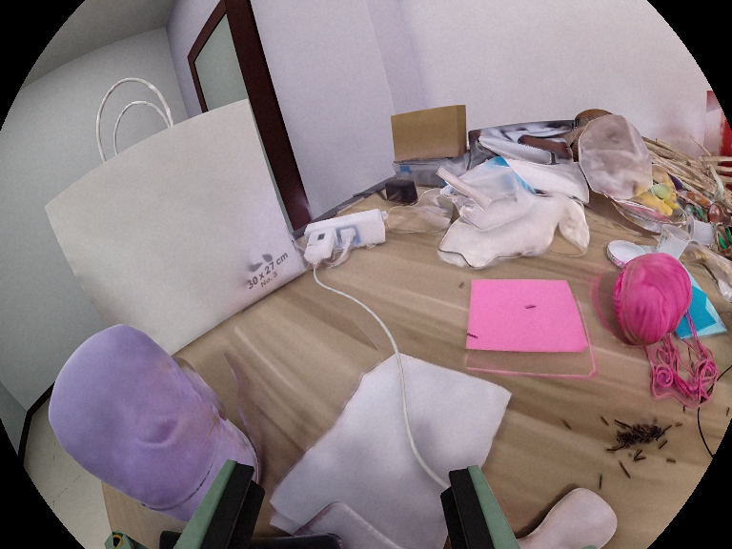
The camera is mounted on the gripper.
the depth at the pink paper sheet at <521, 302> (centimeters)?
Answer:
24.9 cm
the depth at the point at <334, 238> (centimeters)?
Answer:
41.2 cm
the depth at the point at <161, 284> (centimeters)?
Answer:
28.0 cm
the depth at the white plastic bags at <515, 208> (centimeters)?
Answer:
31.9 cm
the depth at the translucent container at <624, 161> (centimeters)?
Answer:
27.5 cm
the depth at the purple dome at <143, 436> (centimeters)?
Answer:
8.3 cm
